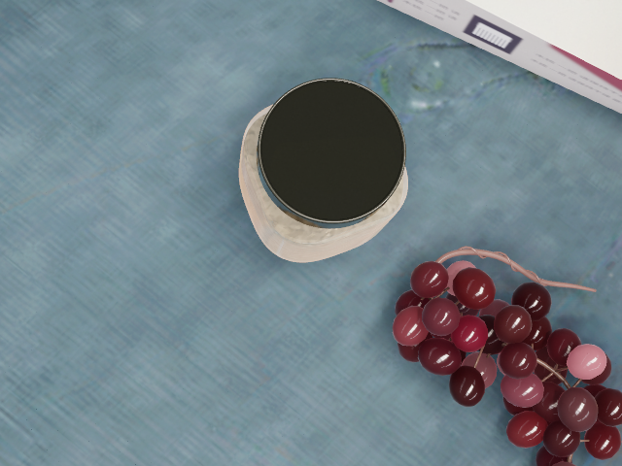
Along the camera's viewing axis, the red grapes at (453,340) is 0.546 metres out.
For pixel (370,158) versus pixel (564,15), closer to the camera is pixel (370,158).
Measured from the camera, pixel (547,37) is 0.565 metres away.
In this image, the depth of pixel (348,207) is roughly 0.487 metres.
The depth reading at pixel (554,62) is 0.584 metres.
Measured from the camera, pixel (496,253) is 0.569 metres away.
